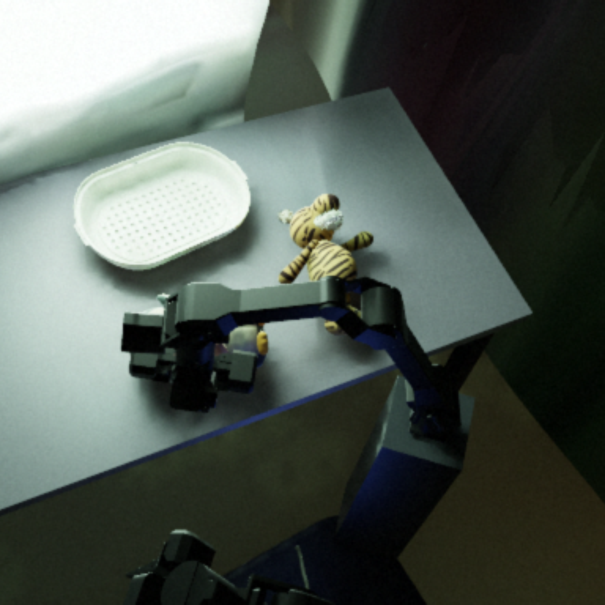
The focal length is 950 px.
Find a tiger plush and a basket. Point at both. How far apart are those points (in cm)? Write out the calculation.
Tiger plush: pixel (315, 224), depth: about 168.9 cm
Basket: pixel (120, 226), depth: about 170.3 cm
Difference across the image: about 35.0 cm
Depth difference = 170.3 - 168.9 = 1.4 cm
Straight-line distance = sqrt(difference across the image^2 + depth difference^2) = sqrt(35.0^2 + 1.4^2) = 35.0 cm
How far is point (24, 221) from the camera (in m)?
1.675
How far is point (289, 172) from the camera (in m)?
1.844
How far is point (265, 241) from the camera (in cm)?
174.9
